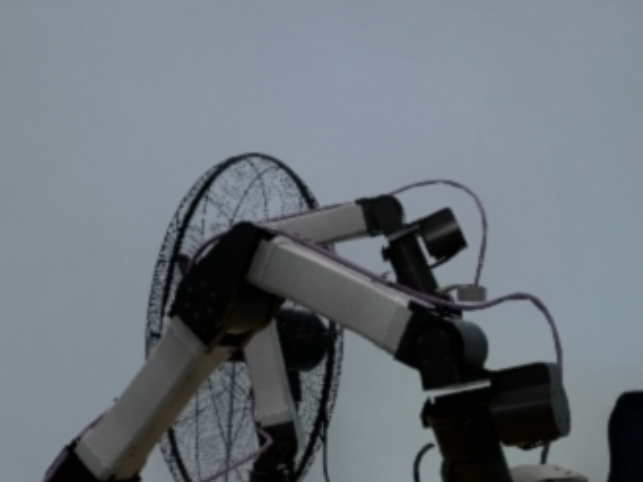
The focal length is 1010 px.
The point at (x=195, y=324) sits 1.04 meters from the camera.
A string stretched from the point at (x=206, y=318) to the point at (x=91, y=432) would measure 0.20 meters.
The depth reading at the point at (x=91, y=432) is 1.11 meters.
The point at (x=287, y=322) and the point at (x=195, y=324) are 1.23 meters apart.
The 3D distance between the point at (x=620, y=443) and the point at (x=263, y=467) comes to 1.09 meters.
